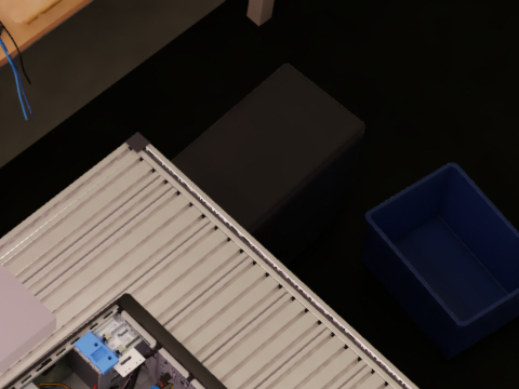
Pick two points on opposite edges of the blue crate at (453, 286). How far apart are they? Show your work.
Physical size ≈ 43.4 cm
Edge pixels: (395, 194), (505, 323)
Apparent size = √((505 − 395)² + (323 − 194)²) = 170 px
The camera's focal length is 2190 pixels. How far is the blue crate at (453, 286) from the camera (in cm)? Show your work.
Depth = focal length × physical size ÷ apparent size = 2190 × 43.4 ÷ 170 = 559.1 cm
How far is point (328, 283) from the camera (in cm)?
571.7
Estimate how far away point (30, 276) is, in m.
4.742
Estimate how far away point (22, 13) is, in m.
5.150
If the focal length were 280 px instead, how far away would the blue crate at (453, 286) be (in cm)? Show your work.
Depth = focal length × physical size ÷ apparent size = 280 × 43.4 ÷ 170 = 71.5 cm
